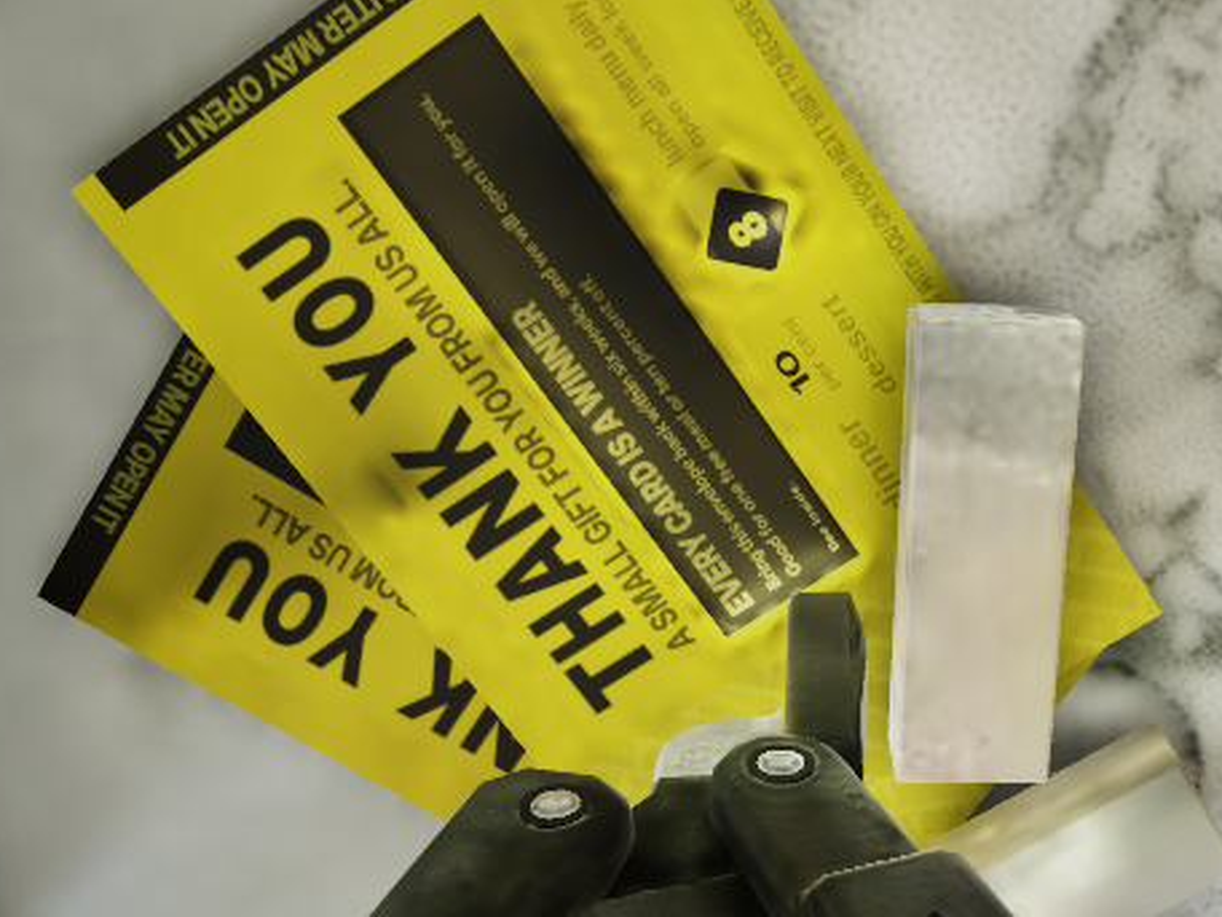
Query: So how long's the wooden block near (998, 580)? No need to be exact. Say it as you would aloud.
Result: eight centimetres
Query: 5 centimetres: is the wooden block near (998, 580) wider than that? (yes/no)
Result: no
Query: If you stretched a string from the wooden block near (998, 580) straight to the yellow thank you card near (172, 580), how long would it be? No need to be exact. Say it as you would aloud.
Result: thirteen centimetres
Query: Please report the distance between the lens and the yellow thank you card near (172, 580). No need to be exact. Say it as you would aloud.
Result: twenty-four centimetres
